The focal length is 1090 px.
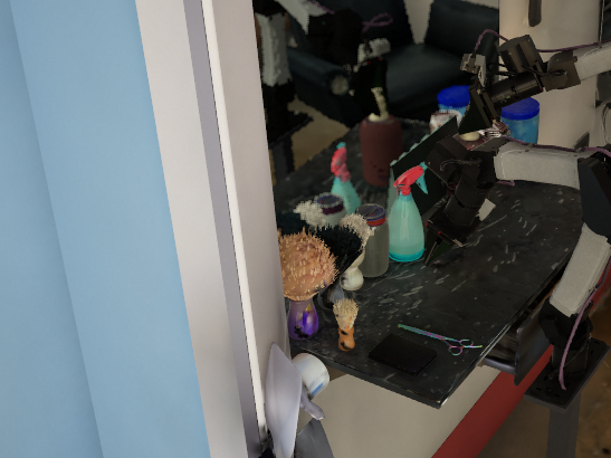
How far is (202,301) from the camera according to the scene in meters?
2.05

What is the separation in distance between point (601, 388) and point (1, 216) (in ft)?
7.06

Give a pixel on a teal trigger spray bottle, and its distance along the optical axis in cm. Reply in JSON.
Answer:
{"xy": [413, 239], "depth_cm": 232.7}

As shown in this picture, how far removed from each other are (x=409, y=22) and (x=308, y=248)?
0.60m

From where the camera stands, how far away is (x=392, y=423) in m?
2.76

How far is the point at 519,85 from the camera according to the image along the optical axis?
7.574ft

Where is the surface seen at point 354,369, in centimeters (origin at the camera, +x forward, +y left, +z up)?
(204.9, -9.3, -26.5)

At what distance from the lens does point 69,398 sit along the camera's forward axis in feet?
8.11

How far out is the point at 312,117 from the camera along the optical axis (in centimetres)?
209.6

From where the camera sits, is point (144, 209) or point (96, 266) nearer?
point (144, 209)

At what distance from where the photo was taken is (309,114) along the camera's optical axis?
2.09 meters

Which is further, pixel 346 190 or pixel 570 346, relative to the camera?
pixel 346 190

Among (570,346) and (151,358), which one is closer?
(570,346)

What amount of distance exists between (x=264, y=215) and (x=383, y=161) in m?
0.64

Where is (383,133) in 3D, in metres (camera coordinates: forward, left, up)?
(2.341, -0.169, 0.206)

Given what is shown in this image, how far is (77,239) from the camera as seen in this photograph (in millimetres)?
2271

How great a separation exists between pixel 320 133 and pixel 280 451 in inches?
24.75

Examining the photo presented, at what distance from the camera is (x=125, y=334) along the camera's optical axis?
2.33m

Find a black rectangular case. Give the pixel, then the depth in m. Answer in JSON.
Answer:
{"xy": [417, 359], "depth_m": 2.040}

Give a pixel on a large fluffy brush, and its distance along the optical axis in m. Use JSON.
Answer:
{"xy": [304, 250], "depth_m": 2.031}
